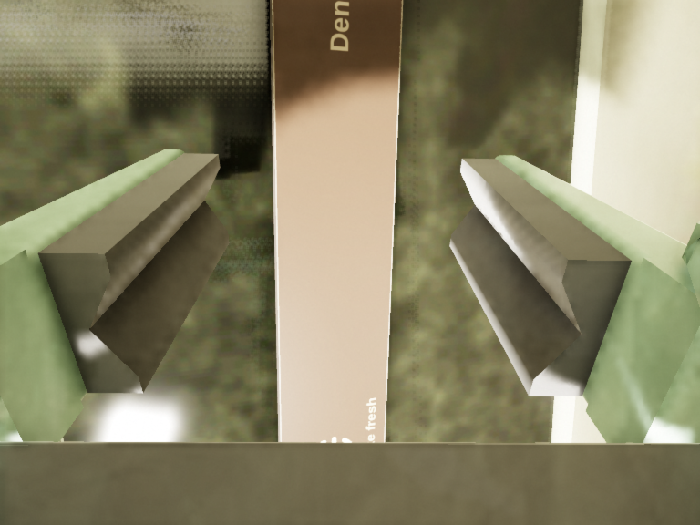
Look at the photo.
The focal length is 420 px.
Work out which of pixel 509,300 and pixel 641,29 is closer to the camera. Pixel 509,300, I think.
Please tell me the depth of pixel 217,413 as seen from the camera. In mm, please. Roughly 135 millimetres.
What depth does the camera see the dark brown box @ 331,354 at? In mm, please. Around 117 millimetres.
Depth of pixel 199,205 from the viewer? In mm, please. Its depth is about 92 millimetres.
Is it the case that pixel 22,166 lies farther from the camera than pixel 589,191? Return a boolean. false
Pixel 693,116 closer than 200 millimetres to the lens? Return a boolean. true
